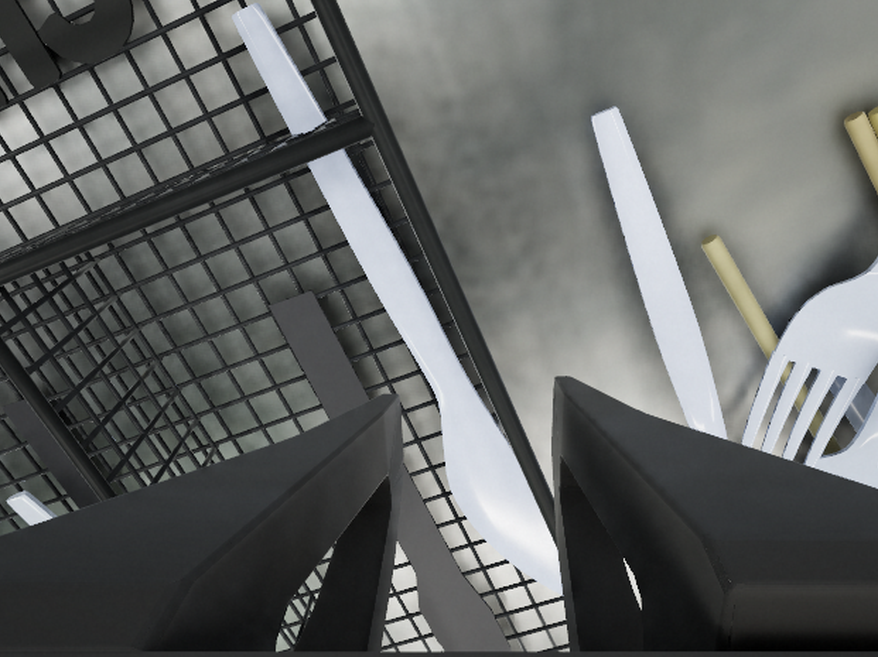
how far is the white plastic fork at (x=832, y=344) off the gripper centerline, left or right?
=> 8.6 centimetres right
Give the distance from the end effector fingertips to the white knife at (x=485, y=474).
=> 8.6 centimetres
What's the left-right separation from the fingertips to the wooden chopstick at (x=870, y=154)?
=> 8.6 centimetres right
For the surface at (x=112, y=269), what's the left/right correction for the gripper?
=> 9.4 centimetres left
